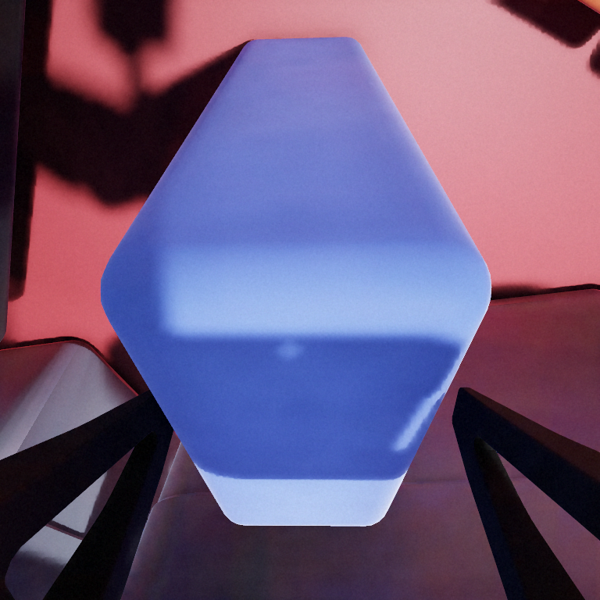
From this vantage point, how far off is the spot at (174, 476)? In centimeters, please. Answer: About 27.7 centimetres
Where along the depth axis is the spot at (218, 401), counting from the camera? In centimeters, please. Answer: About 8.0 centimetres
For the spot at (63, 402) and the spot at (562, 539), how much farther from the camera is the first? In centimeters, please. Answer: About 17.0 centimetres
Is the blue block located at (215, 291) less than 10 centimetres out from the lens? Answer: Yes
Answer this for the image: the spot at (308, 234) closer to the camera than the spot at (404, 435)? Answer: Yes
